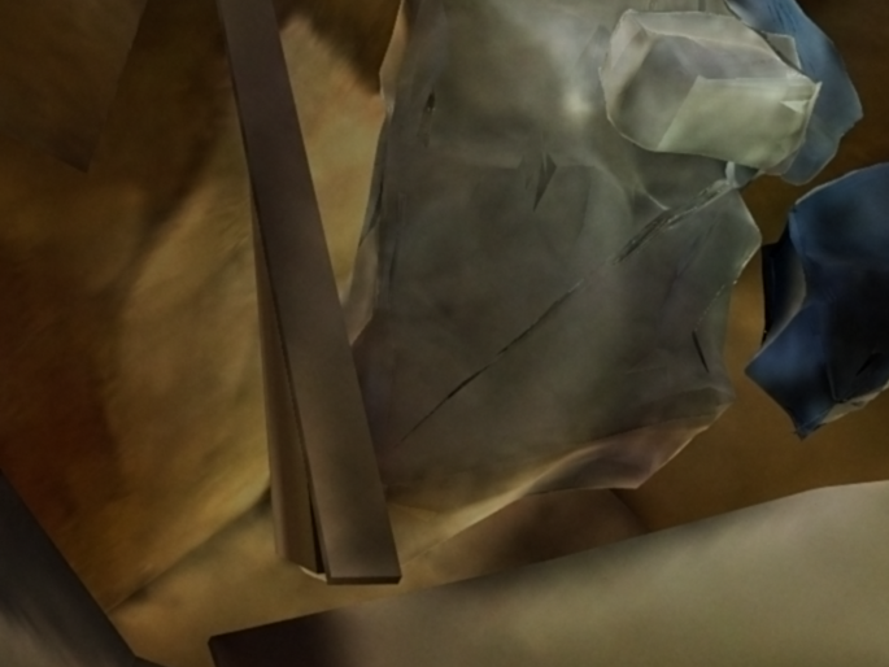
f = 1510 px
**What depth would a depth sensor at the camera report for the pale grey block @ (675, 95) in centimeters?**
Approx. 19.2 centimeters

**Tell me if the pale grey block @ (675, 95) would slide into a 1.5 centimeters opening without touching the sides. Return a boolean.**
False

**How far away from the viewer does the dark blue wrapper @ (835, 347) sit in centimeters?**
Approx. 20.6 centimeters

